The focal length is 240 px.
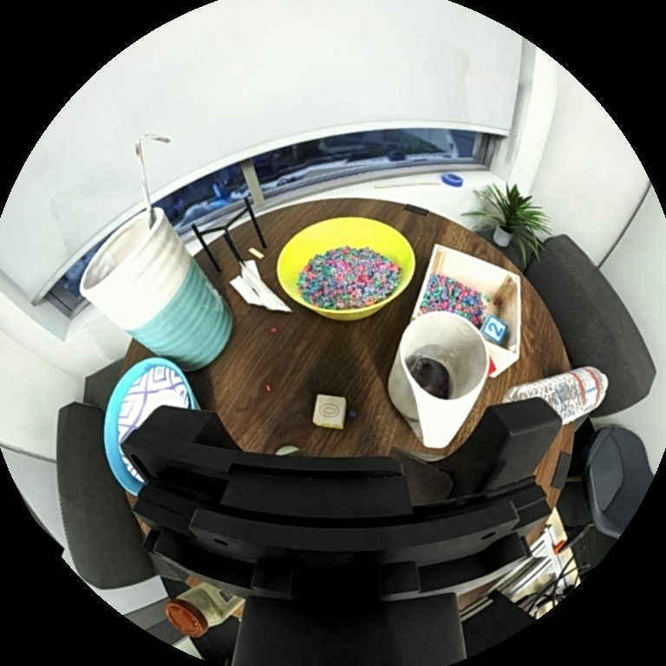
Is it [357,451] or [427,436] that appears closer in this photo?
[427,436]

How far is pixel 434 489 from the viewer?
0.223 feet

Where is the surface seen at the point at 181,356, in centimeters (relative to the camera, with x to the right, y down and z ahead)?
(-19.7, 3.1, 27.3)

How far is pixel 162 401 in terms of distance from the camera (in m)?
0.265

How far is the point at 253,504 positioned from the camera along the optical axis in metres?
0.029

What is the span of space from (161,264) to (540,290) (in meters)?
1.464

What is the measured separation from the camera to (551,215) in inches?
33.24

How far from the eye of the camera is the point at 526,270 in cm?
99.4

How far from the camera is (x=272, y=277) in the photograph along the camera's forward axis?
0.383 meters

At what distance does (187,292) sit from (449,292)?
33.7cm

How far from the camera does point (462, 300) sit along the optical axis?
309 millimetres

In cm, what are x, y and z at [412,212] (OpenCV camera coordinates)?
(16.4, -25.0, 44.0)

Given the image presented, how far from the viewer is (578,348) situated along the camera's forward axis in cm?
74.8

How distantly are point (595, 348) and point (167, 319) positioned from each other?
57.61 inches

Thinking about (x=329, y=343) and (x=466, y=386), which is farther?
(x=329, y=343)

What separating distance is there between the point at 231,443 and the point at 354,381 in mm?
236

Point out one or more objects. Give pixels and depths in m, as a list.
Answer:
- blue bowl (114, 461): 0.190 m
- cube (323, 410): 0.240 m
- yellow bowl (372, 238): 0.342 m
- white mug (464, 359): 0.217 m
- wooden box (495, 289): 0.297 m
